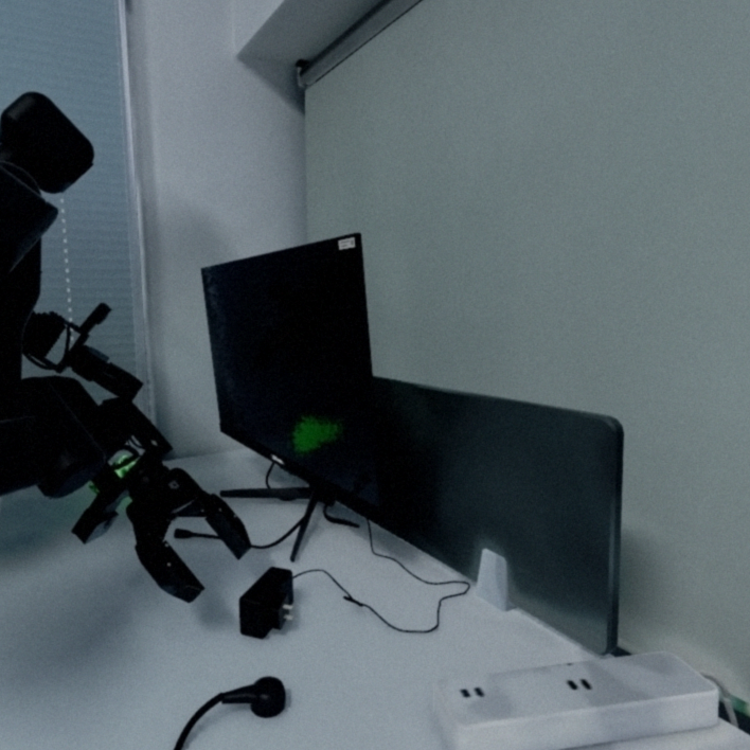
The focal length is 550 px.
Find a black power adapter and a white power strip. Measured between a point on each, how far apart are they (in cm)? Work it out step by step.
Black power adapter: at (260, 610), depth ≈ 62.7 cm
White power strip: at (597, 713), depth ≈ 46.5 cm
Offset in the image plane ≈ 30.3 cm
Depth offset = 62.7 − 46.5 = 16.2 cm
Distance = √(offset in the image plane² + depth offset²) = √(30.3² + 16.2²) = 34.4 cm
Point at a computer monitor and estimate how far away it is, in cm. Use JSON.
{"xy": [301, 304], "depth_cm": 81.4}
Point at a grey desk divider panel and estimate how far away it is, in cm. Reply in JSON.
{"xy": [472, 480], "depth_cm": 72.0}
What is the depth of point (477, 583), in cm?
71.8
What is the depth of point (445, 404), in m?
0.757
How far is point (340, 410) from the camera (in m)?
0.760
